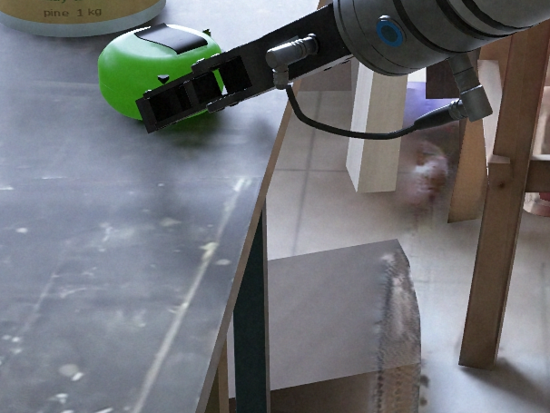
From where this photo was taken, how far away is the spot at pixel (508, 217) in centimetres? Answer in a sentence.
The distance between the camera and the spot at pixel (508, 217) comes out to 239.1cm.
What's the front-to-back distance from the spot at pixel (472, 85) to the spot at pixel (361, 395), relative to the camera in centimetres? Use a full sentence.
The difference in camera distance, the spot at pixel (361, 395) minus the spot at pixel (472, 85), is 142.4cm.
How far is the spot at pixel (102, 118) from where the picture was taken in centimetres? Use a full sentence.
Seen from the camera, the spot at pixel (102, 118) lies at a depth of 100.1cm.
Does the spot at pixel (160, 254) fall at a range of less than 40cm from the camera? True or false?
False
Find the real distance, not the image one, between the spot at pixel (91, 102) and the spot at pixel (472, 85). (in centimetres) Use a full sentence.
Measured in 3D, the distance from the spot at pixel (91, 102) to the spot at pixel (472, 85) is 25.8cm.
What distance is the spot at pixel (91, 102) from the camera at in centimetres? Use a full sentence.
The distance from the camera to the spot at pixel (91, 102) is 101.9cm.
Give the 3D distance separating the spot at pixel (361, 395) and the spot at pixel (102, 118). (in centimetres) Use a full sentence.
Between the spot at pixel (361, 395) and the spot at pixel (102, 118), the distance is 129.8cm.
